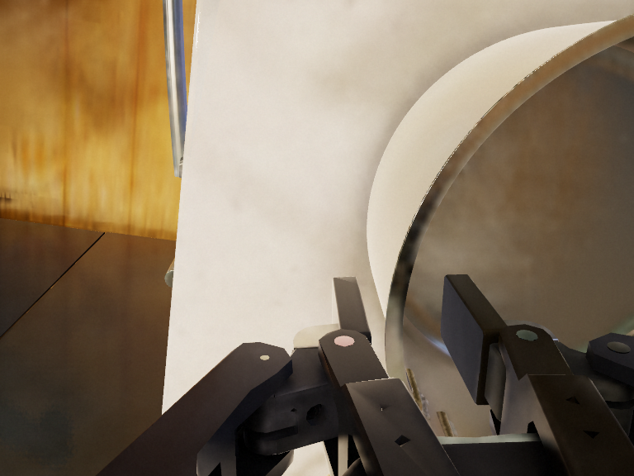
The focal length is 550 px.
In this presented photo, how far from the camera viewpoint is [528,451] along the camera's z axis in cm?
9.4

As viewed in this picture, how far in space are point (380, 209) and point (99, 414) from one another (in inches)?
19.58

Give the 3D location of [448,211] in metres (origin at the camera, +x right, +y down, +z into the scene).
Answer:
(0.059, -0.012, 0.245)

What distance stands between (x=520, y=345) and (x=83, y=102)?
3.768ft

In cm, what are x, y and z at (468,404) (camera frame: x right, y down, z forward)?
(6.4, 7.1, 23.3)

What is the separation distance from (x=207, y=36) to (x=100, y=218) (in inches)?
41.42

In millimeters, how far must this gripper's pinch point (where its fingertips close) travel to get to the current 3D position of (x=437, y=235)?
85

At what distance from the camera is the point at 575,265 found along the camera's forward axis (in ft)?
0.837

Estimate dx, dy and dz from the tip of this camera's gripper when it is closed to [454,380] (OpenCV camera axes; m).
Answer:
(0.037, 0.043, 0.076)

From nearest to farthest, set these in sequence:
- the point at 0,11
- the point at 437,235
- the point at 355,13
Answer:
the point at 355,13 < the point at 437,235 < the point at 0,11

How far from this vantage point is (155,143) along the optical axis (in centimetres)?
113.7

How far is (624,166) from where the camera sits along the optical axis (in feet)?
0.789

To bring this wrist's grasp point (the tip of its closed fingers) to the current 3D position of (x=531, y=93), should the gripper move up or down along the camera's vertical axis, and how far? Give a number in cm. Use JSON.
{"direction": "up", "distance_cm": 5.5}

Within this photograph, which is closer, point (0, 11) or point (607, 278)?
point (607, 278)

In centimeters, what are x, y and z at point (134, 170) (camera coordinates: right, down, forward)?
(-38.4, -14.1, 115.4)

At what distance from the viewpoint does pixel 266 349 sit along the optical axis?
12.1 cm

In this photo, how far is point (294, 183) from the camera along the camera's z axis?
243mm

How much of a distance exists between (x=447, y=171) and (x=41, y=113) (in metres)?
1.160

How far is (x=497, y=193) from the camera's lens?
0.796 ft

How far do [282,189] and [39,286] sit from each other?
714mm

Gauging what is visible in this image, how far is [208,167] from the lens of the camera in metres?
0.239

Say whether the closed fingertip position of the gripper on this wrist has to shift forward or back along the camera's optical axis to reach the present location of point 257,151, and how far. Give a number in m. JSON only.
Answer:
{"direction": "forward", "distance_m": 0.067}

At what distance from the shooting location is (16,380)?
61.3cm

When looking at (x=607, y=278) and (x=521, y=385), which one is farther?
(x=607, y=278)

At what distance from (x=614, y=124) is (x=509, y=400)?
16.8cm

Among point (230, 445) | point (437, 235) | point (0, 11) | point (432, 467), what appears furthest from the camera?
point (0, 11)

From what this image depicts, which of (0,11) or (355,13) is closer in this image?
(355,13)
